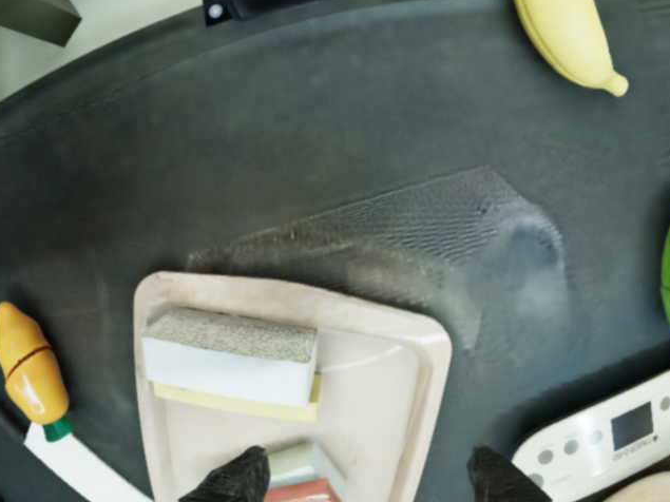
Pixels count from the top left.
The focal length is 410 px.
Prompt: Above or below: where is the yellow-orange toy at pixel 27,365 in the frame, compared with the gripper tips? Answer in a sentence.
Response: In the frame, the yellow-orange toy at pixel 27,365 is above the gripper tips.

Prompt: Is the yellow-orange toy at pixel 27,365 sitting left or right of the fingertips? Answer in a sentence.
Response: Relative to the end effector, the yellow-orange toy at pixel 27,365 falls on the left.

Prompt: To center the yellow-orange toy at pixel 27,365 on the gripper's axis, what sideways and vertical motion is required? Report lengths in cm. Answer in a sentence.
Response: To line the gripper up with the yellow-orange toy at pixel 27,365 in its own frame, it should move 18.2 centimetres left and 2.4 centimetres down.

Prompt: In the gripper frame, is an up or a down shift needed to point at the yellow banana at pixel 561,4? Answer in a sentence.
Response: In the gripper frame, pointing straight at the yellow banana at pixel 561,4 requires the gripper to move up.

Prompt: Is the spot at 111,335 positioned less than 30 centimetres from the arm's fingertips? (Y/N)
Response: Y

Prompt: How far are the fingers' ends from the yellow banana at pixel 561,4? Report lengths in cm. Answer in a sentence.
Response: Measured from the fingertips, the yellow banana at pixel 561,4 is 17.5 centimetres away.

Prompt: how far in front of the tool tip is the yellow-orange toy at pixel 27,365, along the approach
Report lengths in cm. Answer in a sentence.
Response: To be level with the yellow-orange toy at pixel 27,365, the gripper must still advance 3.4 centimetres.

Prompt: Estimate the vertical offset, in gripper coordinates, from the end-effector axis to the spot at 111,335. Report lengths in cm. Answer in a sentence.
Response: For the arm to point straight at the spot at 111,335, its up/down shift in the gripper's frame is 2.2 centimetres down.

